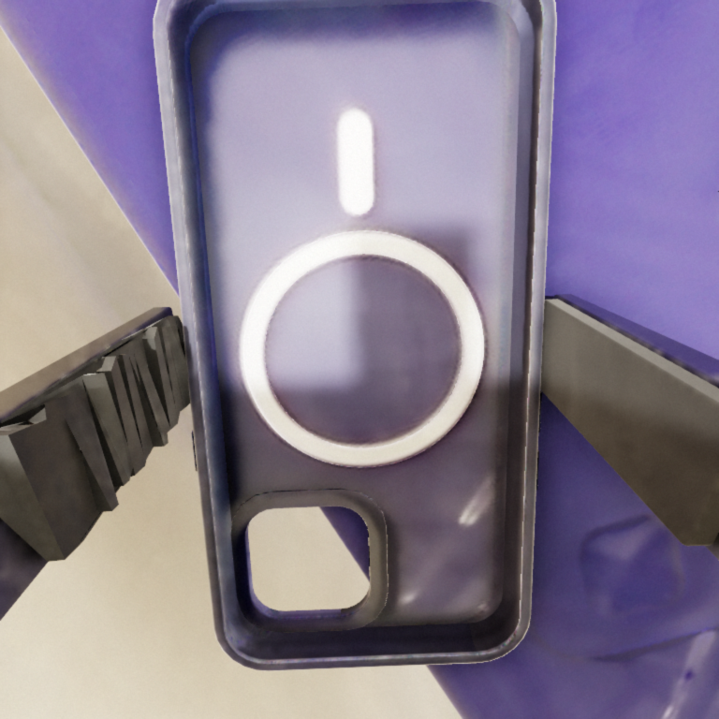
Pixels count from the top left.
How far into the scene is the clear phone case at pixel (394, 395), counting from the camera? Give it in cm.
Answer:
9
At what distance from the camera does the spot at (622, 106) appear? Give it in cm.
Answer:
9
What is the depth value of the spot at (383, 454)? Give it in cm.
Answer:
9
